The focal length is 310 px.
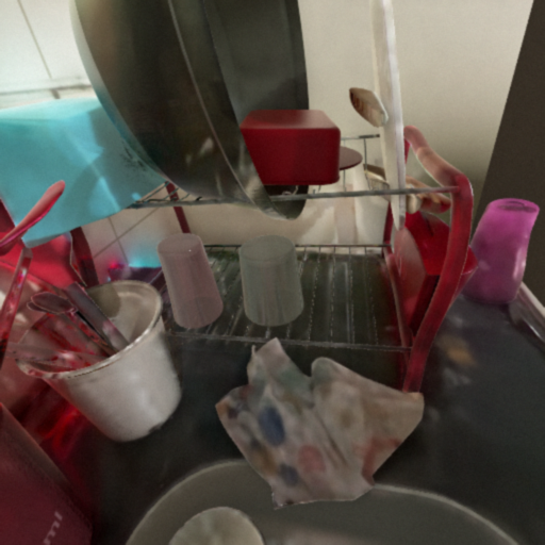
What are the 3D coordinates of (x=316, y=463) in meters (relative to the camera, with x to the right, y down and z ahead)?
(0.035, 0.150, 0.242)

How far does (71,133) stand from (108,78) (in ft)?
0.354

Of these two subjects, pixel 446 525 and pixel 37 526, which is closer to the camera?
pixel 37 526

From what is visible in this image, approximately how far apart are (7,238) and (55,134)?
177 millimetres

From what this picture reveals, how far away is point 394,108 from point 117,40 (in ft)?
0.539

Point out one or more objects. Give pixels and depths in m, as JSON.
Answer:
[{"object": "dark red tub", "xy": [288, 142], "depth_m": 0.243}, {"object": "pink cup", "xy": [506, 236], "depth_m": 0.372}, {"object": "red utensil", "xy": [11, 311], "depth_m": 0.156}, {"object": "glass", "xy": [267, 291], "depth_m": 0.337}, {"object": "patterned cloth", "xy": [310, 433], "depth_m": 0.259}]

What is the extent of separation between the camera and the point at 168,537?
0.271m

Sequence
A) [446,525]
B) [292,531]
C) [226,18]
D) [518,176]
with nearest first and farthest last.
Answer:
[446,525], [292,531], [226,18], [518,176]

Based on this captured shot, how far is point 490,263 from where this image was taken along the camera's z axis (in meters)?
0.391

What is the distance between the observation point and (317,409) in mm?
278

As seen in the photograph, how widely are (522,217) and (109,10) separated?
1.410 ft

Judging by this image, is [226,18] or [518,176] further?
[518,176]

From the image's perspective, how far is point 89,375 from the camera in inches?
8.92

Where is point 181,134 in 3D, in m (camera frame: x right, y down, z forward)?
(-0.058, -0.087, 0.194)

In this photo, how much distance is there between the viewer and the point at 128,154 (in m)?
0.290

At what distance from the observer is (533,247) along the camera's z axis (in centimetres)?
55.1

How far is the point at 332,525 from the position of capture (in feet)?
0.951

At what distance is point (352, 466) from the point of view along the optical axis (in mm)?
245
